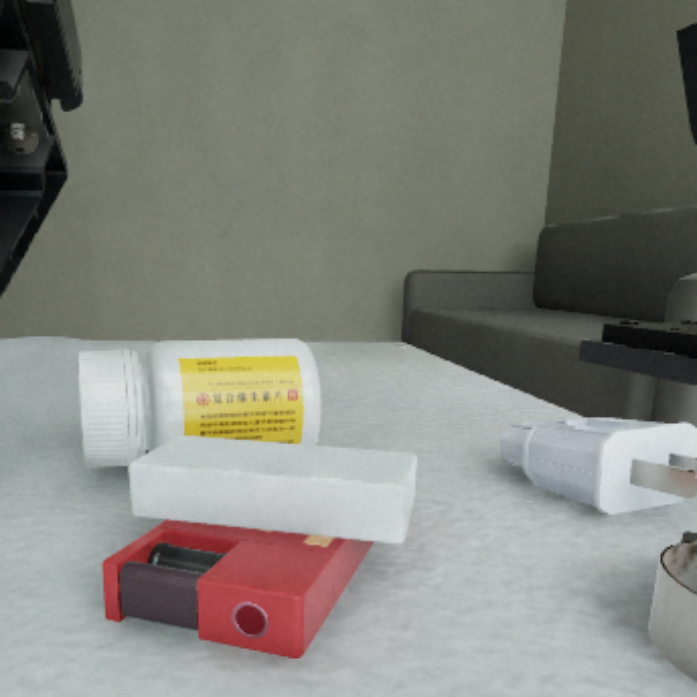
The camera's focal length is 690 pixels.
### So how far away from us is the white electric plug seen at (647, 458) in this picture (m)? Number only.
0.17

### please estimate depth for the white block seen at (294, 477)
[m] Number only.
0.12

### For this image, determine the depth of the point at (576, 596). [m] Number only.
0.12

### Next: depth of the point at (517, 525) minus depth of the flat red box seen at (163, 582). [m] Number only.
0.06

### camera distance: the point at (422, 655) less than the point at (114, 541)? (yes/no)
Yes

### Tell me if the point at (503, 550) is beyond 0.1 meters from the camera. (yes/no)
Yes

### How much distance separates the camera from the point at (541, 440) (m)? Number only.
0.18

### Give the depth of the point at (88, 460) relative to the camera. [m] Number only.
0.17

